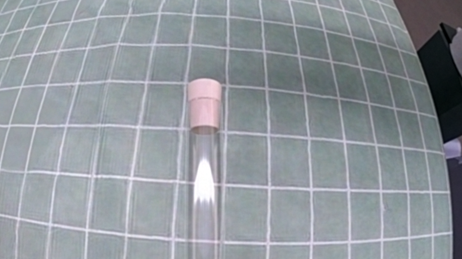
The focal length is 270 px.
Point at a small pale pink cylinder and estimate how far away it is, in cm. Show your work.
Pixel: (198, 87)
Endpoints: (187, 89), (221, 89)
Span in pixels = 221 − 187 = 34 px
Real span ≈ 1.9 cm
Distance = focal length × real span ÷ span in pixels = 270 × 1.9 ÷ 34 = 15.1 cm
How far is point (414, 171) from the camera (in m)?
0.228
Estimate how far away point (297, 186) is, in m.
0.224
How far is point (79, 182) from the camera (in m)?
0.222
